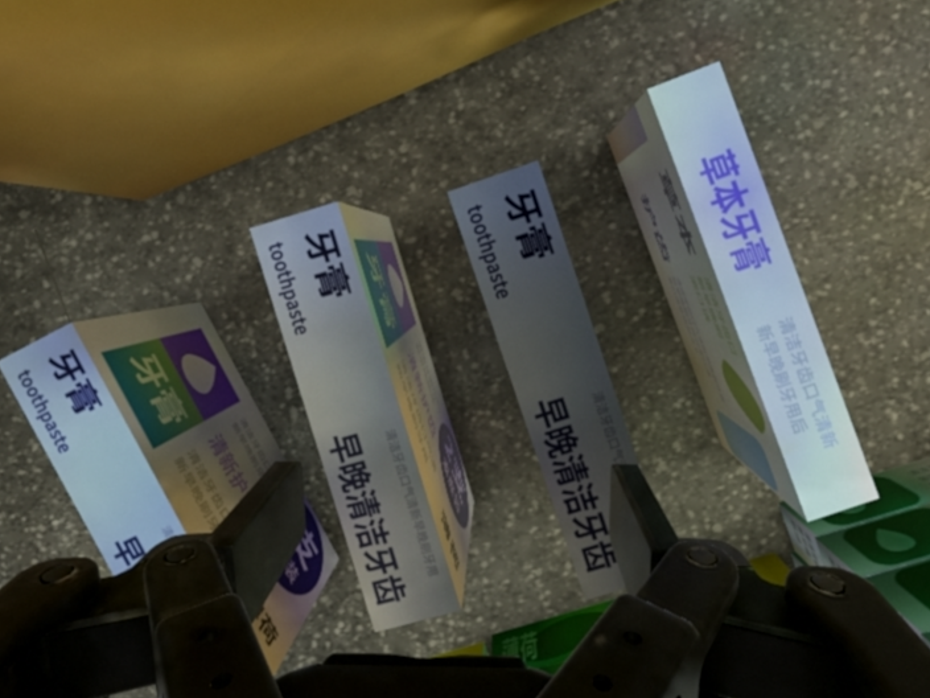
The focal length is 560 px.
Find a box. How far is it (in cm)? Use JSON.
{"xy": [579, 443], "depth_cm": 29.3}
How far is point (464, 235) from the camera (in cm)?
28.9
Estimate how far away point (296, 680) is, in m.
0.08
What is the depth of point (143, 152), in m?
0.36
